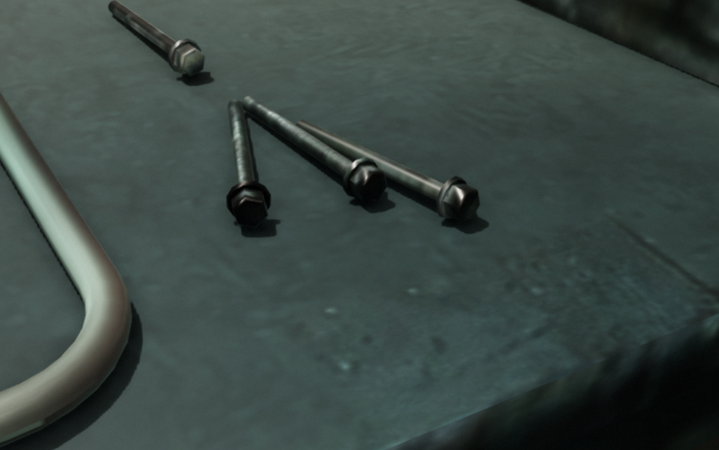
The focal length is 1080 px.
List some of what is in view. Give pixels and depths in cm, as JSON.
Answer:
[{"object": "long silver bolt", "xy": [182, 55], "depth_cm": 31.3}]

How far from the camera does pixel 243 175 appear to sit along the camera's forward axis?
0.261m

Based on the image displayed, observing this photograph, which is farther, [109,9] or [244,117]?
[109,9]

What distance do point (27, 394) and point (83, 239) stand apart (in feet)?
0.161

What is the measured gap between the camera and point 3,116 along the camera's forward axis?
0.276 meters

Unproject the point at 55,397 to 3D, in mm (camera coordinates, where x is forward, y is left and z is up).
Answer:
(193, 54, -31)

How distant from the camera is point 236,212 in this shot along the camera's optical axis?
0.249m

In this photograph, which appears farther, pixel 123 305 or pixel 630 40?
pixel 630 40

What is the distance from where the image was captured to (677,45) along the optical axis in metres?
0.331

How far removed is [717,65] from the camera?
1.056 ft

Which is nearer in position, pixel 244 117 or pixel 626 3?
pixel 244 117

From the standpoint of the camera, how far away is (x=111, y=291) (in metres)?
0.217

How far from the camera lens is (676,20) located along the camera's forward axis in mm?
328

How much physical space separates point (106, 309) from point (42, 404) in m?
0.026

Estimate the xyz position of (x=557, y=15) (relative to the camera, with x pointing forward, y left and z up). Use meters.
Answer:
(0.366, -0.067, 0.071)

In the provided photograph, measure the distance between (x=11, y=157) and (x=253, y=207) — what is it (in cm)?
6.3

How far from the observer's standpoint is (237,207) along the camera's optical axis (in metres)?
0.248

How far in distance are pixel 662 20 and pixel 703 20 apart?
15 mm
